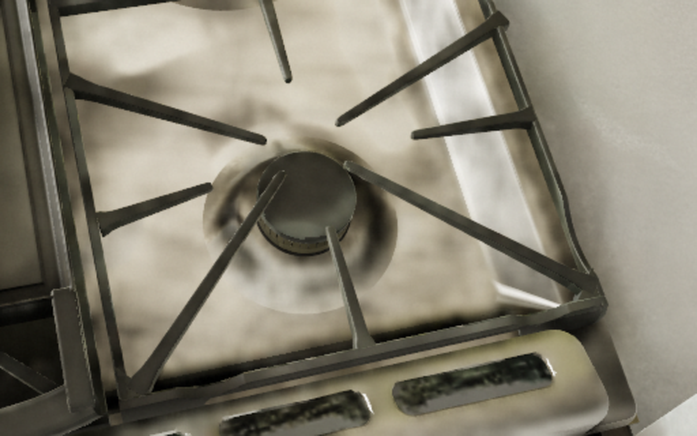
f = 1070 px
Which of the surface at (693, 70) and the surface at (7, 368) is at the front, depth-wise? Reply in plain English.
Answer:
Comparing the surface at (693, 70) with the surface at (7, 368), the nearer to the camera is the surface at (7, 368).
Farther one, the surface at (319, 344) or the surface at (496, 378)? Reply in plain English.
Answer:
Of the surface at (319, 344) and the surface at (496, 378), the more distant from the viewpoint is the surface at (319, 344).
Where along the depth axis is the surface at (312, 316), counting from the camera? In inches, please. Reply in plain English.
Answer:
The camera depth at the surface at (312, 316) is 25.7 inches.
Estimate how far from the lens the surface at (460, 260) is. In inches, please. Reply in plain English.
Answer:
The camera sees the surface at (460, 260) at a depth of 26.9 inches.
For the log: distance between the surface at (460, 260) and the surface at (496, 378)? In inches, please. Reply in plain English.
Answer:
Measured point to point, the surface at (460, 260) and the surface at (496, 378) are 5.5 inches apart.
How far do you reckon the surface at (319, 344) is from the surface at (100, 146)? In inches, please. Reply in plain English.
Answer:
The real-world distance between the surface at (319, 344) and the surface at (100, 146) is approximately 7.5 inches.
